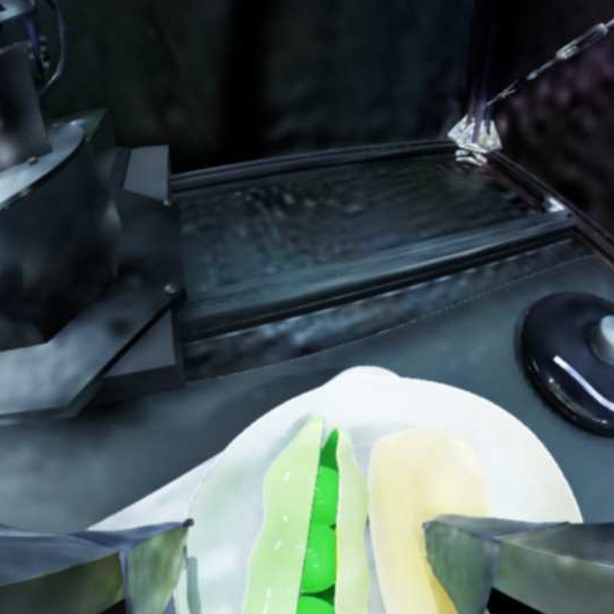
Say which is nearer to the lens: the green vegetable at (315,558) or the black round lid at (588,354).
The green vegetable.
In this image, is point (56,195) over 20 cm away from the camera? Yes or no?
No.
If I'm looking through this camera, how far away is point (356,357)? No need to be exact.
Around 21 cm.
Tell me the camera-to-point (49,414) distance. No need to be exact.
Around 14 cm.
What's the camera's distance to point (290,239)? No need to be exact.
Around 29 cm.
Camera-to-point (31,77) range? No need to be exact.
Around 12 cm.
